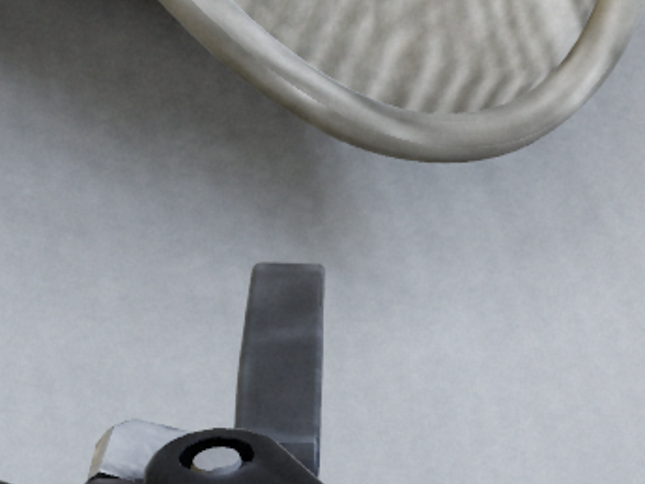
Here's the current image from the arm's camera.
How far does the camera sit from the point at <316, 408>? 130 mm
What depth would a depth sensor at the camera report for the point at <462, 34>? 210 mm
camera to the point at <372, 144> distance pls 209 mm
The point at <305, 314> — depth? 145 mm
